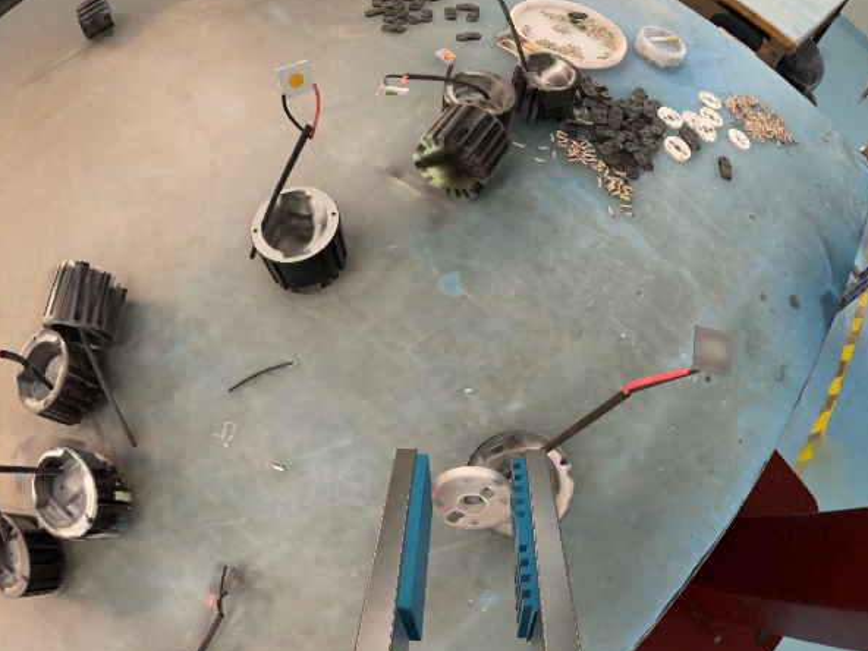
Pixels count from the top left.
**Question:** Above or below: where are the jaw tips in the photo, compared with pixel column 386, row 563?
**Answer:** Above.

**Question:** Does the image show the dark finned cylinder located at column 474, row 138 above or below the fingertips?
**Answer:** Above.

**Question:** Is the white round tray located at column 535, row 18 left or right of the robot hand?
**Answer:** right

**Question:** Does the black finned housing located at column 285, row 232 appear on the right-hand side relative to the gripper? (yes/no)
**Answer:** No.

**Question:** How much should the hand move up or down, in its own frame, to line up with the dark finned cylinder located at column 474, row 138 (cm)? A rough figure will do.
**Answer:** up by 7

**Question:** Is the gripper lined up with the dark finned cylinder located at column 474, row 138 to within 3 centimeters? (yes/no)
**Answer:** No.

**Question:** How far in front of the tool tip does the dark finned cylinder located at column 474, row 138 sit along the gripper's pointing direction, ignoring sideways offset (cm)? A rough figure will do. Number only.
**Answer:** 18

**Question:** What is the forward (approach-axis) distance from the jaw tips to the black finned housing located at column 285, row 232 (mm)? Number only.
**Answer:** 157

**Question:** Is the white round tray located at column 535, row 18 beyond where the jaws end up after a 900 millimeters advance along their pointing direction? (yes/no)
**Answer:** No.

